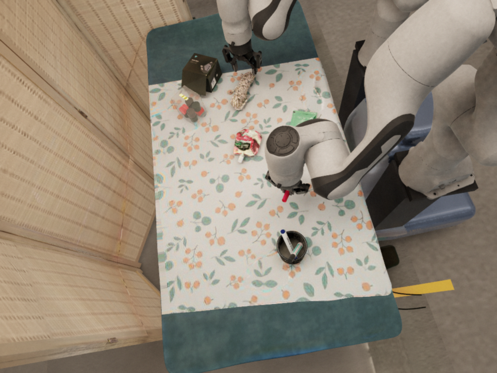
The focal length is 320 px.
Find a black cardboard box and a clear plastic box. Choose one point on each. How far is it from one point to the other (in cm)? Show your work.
Black cardboard box: pixel (196, 77), depth ≈ 121.2 cm
Clear plastic box: pixel (197, 110), depth ≈ 119.1 cm
Difference in the image plane ≈ 13.2 cm
Depth difference = 121.2 − 119.1 = 2.1 cm
Distance = √(difference in the image plane² + depth difference²) = √(13.2² + 2.1²) = 13.4 cm
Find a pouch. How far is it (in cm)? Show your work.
Position in the image: (252, 139)
Opposite edges: (243, 157), (250, 130)
Size in pixels = √((250 − 243)² + (157 − 130)²) = 28 px
Actual size ≈ 10.6 cm
Depth = focal length × actual size ÷ size in pixels = 320 × 10.6 ÷ 28 = 121.1 cm
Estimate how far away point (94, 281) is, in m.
1.181
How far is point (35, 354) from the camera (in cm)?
62.5
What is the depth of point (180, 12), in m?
1.427
